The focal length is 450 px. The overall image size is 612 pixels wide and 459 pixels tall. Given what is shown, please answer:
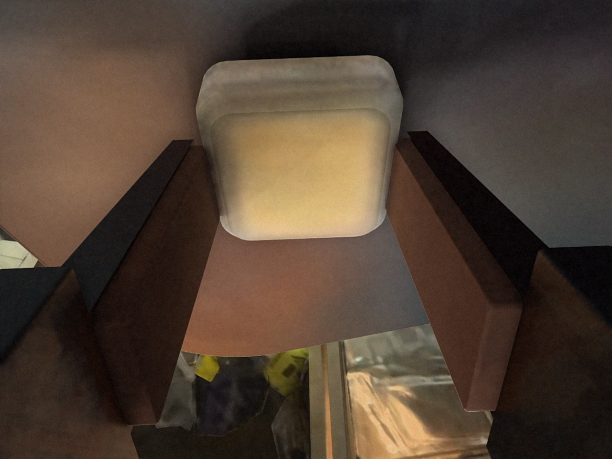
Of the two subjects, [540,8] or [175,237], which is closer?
[175,237]

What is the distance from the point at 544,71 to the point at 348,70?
0.144 ft

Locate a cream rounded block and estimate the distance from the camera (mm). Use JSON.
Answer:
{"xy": [280, 156], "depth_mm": 74}

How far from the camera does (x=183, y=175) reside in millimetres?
67

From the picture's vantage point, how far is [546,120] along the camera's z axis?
0.096 meters

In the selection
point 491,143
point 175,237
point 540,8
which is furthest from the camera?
point 491,143

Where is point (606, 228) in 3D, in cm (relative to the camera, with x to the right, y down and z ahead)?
(8.1, 0.0, 12.1)

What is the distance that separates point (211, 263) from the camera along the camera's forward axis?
12.6 centimetres

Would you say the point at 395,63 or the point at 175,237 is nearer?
the point at 175,237

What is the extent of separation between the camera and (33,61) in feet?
0.276

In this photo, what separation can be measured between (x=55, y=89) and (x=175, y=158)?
0.036m

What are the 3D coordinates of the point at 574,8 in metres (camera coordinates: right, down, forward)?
(0.048, -0.039, 0.080)

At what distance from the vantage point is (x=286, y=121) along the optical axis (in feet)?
0.228

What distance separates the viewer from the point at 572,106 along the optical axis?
94 mm

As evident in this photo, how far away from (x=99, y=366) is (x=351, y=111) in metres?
0.049

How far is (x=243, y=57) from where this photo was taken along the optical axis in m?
0.085

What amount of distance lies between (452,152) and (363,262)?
41mm

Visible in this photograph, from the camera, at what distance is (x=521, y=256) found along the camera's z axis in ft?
0.146
